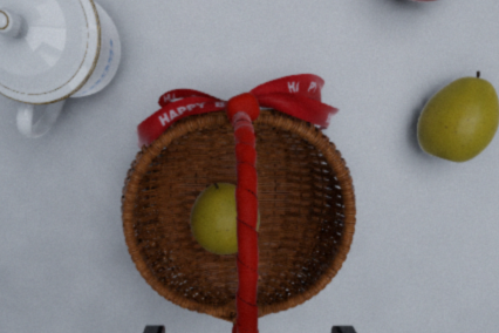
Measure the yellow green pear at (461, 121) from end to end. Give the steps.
Actual span ≈ 5.9 cm
Edge pixels: (434, 94), (487, 147)
Apparent span = √((487 − 434)² + (147 − 94)²) = 75 px
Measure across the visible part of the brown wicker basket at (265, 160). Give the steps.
Actual span ≈ 17.0 cm
Edge pixels: (129, 253), (354, 225)
Apparent span = √((354 − 129)² + (253 − 225)²) = 227 px
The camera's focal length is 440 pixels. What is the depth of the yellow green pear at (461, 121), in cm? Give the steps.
Distance from the camera = focal length × actual span ÷ apparent span = 440 × 5.9 ÷ 75 = 34.6 cm
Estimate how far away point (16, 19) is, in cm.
25.3
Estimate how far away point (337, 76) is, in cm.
38.5
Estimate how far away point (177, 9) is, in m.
0.371
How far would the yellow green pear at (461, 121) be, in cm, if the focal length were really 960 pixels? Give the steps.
Distance from the camera = focal length × actual span ÷ apparent span = 960 × 5.9 ÷ 75 = 75.5 cm
